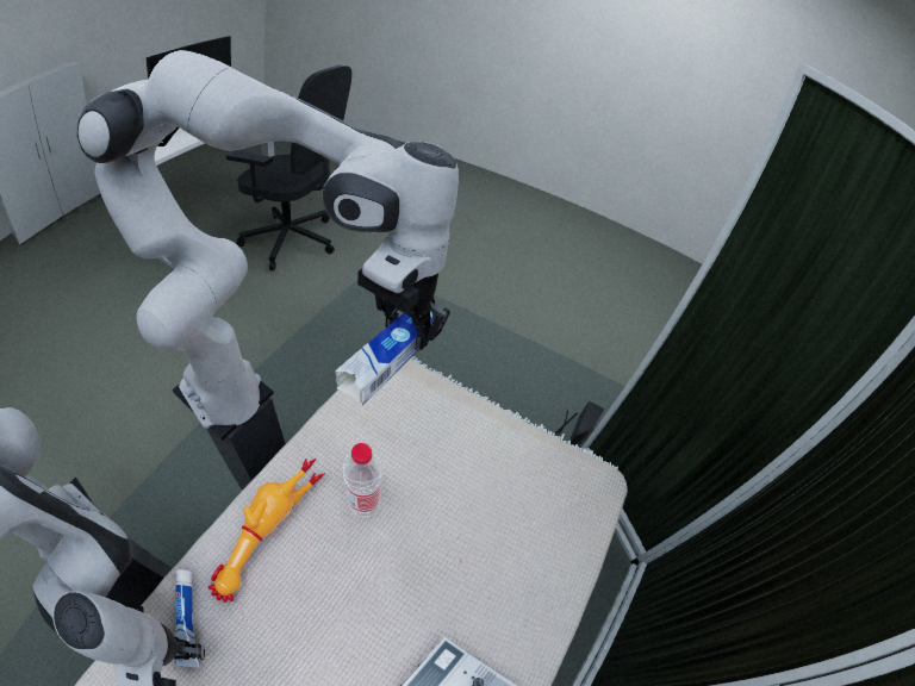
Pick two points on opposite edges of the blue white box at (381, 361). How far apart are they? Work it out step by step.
Physical size: about 6.7 cm
Edges: (366, 344), (393, 374)
Size in the image = sqrt((393 - 366)^2 + (374 - 344)^2) = 40 px
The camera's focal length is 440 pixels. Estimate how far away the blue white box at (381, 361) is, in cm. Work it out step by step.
Depth = focal length * physical size / size in the image = 440 * 6.7 / 40 = 73.7 cm
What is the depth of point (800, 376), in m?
0.825
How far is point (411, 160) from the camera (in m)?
0.493
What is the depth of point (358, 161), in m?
0.527
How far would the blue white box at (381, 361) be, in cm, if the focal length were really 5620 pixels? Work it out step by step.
Depth = focal length * physical size / size in the image = 5620 * 6.7 / 40 = 941.4 cm
